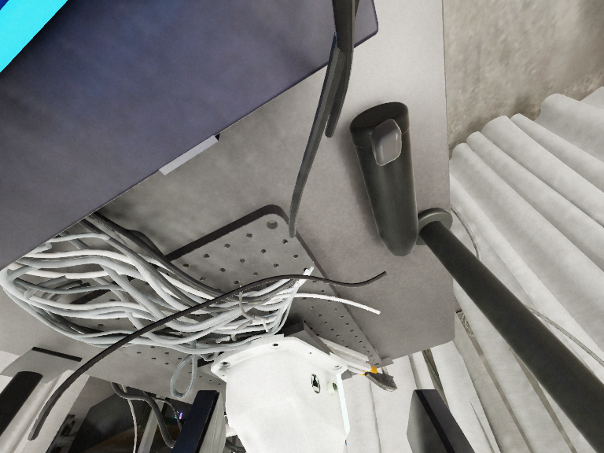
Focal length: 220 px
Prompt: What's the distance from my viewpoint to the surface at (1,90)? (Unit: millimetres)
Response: The camera is 71 millimetres from the surface at (1,90).

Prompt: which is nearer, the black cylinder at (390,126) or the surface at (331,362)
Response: It's the black cylinder at (390,126).

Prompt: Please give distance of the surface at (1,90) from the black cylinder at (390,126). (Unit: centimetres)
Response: Straight line: 16.2 centimetres.

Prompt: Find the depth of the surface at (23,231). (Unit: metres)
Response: The depth is 0.101 metres.

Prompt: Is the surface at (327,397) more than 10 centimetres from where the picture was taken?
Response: Yes.

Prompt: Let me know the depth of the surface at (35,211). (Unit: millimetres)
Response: Somewhere near 96 millimetres.

